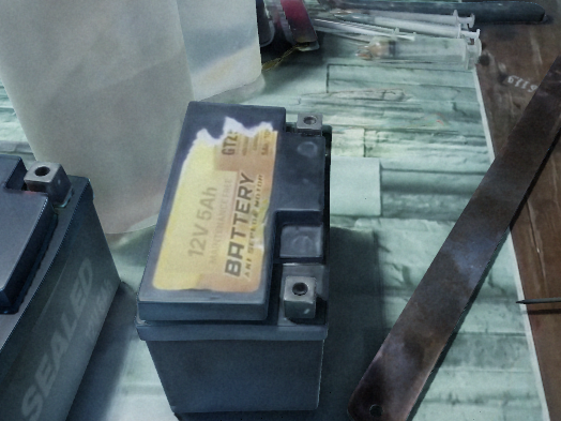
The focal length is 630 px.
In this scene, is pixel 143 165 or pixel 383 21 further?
pixel 383 21

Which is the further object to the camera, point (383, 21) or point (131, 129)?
point (383, 21)

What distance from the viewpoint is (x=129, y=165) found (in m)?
0.323

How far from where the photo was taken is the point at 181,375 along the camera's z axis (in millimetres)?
267

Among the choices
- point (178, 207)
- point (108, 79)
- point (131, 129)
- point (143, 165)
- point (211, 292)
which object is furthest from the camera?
point (143, 165)

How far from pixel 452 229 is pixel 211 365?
0.540ft

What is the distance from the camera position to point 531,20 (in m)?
0.499

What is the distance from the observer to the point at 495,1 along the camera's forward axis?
1.654 ft

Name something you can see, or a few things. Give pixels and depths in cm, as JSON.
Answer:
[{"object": "dark grey battery", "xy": [247, 194], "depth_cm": 26.1}, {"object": "dark flat metal bar", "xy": [472, 243], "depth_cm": 34.7}]

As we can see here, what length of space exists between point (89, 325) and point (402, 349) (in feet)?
0.486

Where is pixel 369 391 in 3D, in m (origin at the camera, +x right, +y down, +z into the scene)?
(0.042, 0.085, 0.294)

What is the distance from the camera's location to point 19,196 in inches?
10.47

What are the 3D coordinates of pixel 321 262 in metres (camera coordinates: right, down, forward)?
(0.017, 0.021, 0.252)

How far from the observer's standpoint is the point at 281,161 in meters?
0.273

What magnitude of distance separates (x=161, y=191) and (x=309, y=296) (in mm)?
145

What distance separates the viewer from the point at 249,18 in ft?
1.335

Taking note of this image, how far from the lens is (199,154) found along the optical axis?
0.904 ft

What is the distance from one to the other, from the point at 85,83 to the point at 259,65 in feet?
0.593
